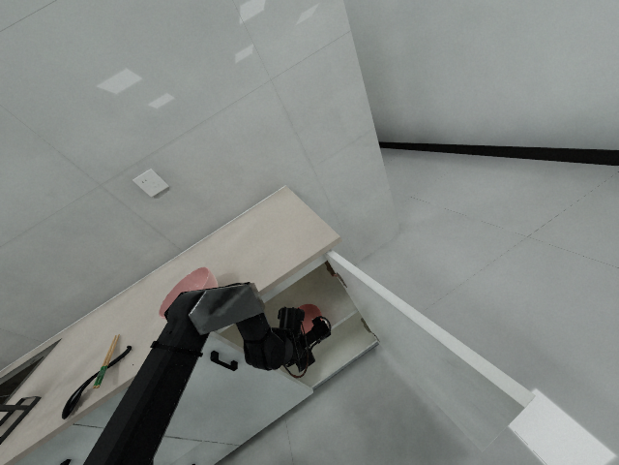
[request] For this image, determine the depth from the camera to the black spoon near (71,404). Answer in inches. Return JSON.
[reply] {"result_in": 17.4}
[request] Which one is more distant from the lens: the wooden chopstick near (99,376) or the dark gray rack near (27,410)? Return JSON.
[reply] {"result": "dark gray rack"}
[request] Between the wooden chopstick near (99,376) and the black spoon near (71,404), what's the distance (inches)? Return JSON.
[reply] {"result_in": 3.1}
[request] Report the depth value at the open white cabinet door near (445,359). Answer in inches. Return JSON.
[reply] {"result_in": 11.1}
